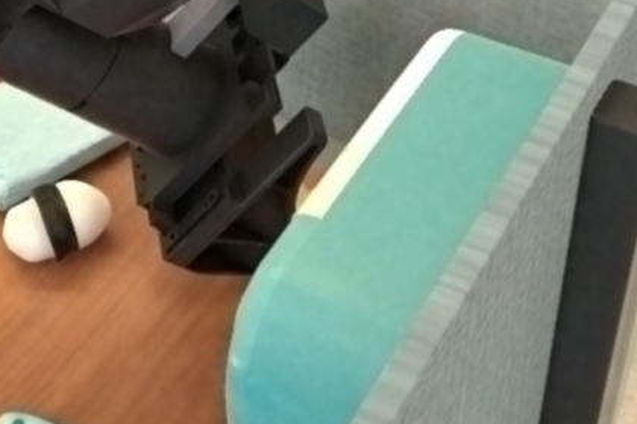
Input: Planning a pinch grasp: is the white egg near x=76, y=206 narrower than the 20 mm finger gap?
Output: Nope
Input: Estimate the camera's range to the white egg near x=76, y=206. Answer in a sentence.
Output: It's 714 mm away.
